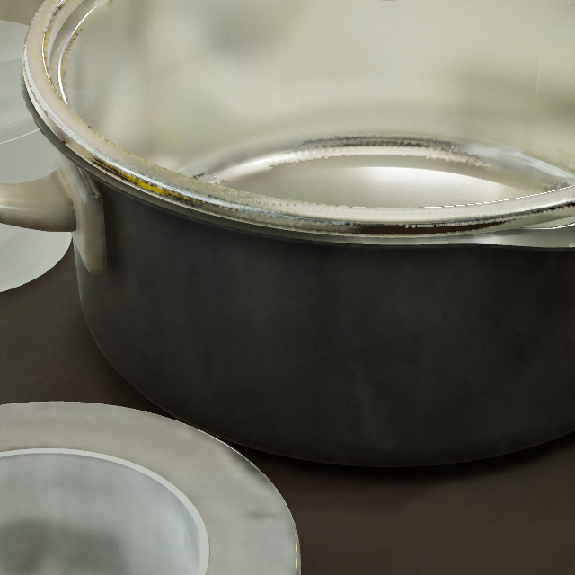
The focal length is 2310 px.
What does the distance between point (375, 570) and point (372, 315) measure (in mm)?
65

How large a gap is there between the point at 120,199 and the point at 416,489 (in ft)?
0.36

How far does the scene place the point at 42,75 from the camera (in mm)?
623

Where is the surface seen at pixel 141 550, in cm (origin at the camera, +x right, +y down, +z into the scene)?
(-3.5, 6.3, 55.4)

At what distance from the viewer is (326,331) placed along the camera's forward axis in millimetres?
589

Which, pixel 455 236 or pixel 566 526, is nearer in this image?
pixel 455 236

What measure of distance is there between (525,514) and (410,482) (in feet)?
0.11

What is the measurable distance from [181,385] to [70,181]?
63mm

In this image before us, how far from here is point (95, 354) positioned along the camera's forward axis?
67.2cm

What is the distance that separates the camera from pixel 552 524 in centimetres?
60.4

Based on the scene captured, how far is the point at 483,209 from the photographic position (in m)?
0.56

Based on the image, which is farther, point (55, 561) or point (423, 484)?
point (423, 484)

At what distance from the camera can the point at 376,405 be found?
1.971 feet

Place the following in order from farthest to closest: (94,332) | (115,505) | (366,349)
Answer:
1. (94,332)
2. (366,349)
3. (115,505)

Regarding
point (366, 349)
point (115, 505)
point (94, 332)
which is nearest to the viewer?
point (115, 505)

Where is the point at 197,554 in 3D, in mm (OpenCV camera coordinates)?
(-21, 61, 528)

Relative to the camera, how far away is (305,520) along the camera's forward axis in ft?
1.99

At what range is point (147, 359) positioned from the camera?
2.060 feet

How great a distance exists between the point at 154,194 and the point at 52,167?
74 millimetres

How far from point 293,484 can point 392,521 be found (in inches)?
1.20

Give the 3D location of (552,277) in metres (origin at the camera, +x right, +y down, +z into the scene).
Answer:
(0.067, -0.003, 0.586)

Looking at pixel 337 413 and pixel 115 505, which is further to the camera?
pixel 337 413

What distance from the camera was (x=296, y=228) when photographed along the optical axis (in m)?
0.56
